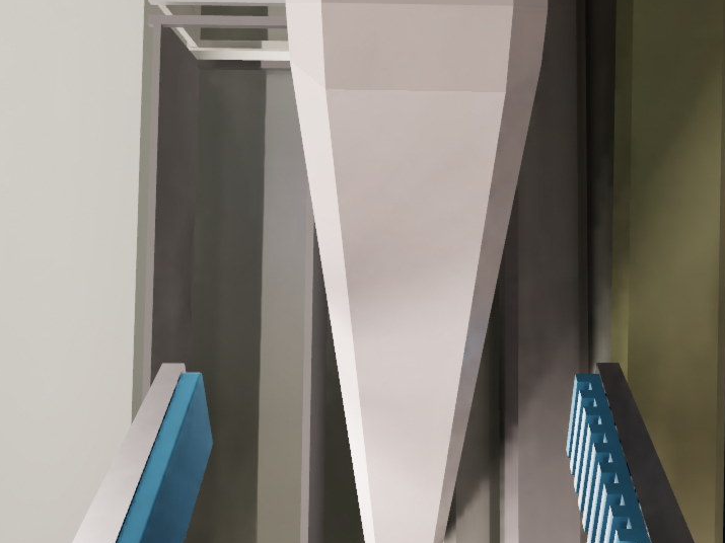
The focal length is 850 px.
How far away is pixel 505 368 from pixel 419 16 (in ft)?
0.693

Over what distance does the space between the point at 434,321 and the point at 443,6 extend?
62 millimetres

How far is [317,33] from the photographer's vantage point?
0.085m

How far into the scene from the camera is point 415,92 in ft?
0.290

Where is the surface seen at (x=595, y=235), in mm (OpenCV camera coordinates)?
(76, -12, 272)

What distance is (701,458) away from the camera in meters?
0.246

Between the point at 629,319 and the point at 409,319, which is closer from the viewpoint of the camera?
the point at 409,319

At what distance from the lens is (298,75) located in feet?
0.300

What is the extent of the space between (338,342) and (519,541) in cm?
15.4

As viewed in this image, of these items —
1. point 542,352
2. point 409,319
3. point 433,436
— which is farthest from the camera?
point 542,352

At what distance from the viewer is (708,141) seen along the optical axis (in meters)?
0.244

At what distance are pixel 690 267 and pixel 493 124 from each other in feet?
0.570

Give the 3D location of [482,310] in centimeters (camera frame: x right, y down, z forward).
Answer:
(1.9, 0.6, 13.6)

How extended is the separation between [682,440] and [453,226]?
168mm

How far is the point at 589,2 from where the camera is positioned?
0.285 metres

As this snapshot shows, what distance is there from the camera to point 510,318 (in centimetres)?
28.2

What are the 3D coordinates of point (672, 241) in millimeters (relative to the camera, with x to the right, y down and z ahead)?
(91, -9, 245)

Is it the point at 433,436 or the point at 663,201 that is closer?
the point at 433,436

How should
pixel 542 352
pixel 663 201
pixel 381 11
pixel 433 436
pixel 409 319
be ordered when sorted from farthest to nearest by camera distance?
1. pixel 542 352
2. pixel 663 201
3. pixel 433 436
4. pixel 409 319
5. pixel 381 11

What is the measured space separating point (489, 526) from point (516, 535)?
0.049 ft

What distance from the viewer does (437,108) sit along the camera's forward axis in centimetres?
9.0

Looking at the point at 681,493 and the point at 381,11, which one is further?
the point at 681,493

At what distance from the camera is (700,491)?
0.807 feet
